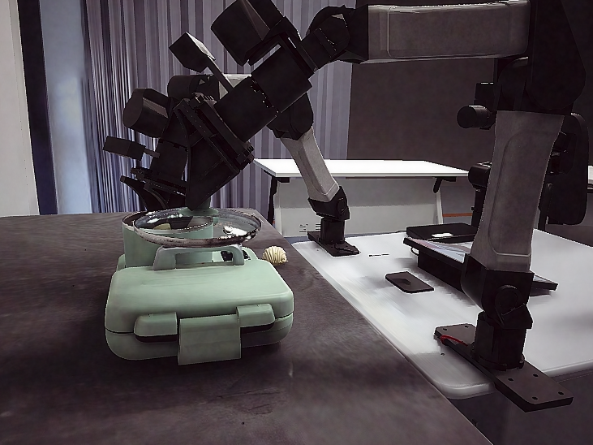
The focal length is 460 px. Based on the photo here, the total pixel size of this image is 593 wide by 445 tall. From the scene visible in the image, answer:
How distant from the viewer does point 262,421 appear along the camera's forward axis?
52.2cm

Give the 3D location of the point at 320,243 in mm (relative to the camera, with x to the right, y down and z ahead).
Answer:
(61, 53, 1191)

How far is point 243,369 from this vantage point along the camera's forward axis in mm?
622

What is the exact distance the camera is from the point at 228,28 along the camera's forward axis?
496mm

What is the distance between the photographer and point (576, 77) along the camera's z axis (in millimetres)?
513

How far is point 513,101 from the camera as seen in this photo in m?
0.566

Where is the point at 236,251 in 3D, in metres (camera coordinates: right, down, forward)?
(-0.097, 0.047, 0.747)

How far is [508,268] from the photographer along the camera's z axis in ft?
1.896

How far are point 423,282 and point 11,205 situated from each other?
140.0 cm

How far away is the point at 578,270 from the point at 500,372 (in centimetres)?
52.7

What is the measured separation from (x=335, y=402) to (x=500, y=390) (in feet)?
0.715

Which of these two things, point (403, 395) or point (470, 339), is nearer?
point (403, 395)

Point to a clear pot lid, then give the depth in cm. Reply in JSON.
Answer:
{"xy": [204, 221], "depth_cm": 54.1}

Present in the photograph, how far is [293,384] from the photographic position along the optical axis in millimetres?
594

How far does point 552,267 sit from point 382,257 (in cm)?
37.0

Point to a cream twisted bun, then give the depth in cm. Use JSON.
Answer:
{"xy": [271, 253], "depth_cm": 101.9}

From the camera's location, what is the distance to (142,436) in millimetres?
491

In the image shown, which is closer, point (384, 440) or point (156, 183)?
point (384, 440)

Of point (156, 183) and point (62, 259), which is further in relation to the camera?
point (62, 259)
